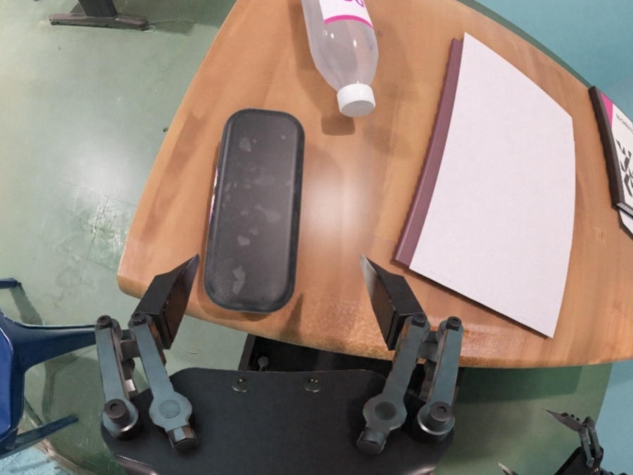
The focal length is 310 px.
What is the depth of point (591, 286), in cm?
26.2
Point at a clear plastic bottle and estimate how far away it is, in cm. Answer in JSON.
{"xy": [349, 55], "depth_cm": 22.7}
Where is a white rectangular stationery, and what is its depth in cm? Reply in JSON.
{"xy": [508, 223], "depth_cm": 25.6}
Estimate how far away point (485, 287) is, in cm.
23.8
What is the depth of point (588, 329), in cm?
24.8
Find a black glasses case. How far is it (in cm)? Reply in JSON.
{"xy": [250, 261], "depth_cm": 20.0}
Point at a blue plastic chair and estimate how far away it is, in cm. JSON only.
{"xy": [13, 347], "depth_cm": 44.6}
